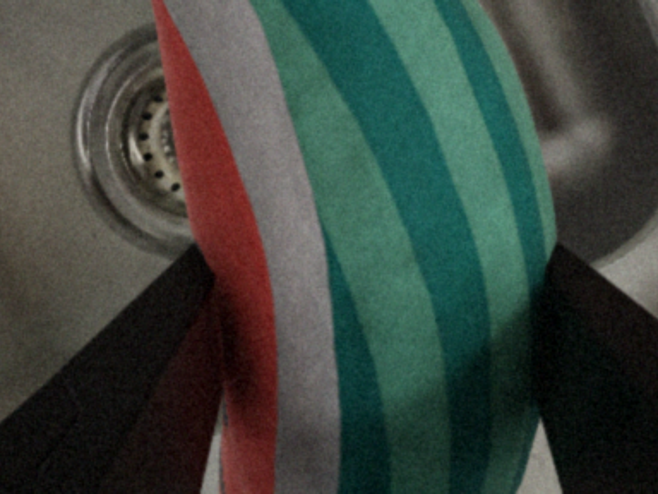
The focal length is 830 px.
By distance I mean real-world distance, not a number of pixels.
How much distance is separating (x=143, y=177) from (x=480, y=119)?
368 millimetres

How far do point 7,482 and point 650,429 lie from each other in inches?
2.29

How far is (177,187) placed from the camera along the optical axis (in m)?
0.44

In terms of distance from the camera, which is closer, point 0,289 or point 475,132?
point 475,132

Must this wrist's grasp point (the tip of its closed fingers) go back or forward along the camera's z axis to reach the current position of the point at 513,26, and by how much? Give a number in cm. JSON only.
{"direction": "forward", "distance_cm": 27.7}

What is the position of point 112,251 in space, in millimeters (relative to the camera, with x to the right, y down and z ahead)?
(-115, 2, 440)

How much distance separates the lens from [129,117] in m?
0.43

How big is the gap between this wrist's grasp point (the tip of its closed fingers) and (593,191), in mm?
283

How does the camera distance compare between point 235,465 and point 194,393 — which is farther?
point 235,465

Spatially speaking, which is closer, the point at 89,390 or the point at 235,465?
the point at 89,390

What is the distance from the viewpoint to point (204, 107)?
93 millimetres

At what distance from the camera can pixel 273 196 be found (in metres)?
0.09

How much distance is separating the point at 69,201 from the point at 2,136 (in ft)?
0.16

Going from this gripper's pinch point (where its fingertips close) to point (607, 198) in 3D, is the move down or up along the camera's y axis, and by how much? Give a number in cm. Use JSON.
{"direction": "up", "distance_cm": 2.4}

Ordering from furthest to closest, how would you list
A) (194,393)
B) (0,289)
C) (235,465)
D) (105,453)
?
(0,289) → (235,465) → (194,393) → (105,453)

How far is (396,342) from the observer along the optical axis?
0.302 ft

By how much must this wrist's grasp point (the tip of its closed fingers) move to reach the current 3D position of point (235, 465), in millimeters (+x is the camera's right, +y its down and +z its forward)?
(-18, 28, 2)

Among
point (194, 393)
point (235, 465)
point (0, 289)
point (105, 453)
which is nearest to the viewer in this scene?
point (105, 453)

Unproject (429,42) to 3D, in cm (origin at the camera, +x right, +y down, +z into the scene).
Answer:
(1.1, -2.2, 8.9)

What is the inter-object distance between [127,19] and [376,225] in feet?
1.19

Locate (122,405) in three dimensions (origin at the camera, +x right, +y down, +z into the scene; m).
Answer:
(-0.020, 0.015, 0.079)

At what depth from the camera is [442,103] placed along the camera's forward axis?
90 mm

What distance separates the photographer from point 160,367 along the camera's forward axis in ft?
0.28

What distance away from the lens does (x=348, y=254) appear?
90 mm

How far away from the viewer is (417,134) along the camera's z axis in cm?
8.8

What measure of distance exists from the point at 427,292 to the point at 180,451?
0.03 m
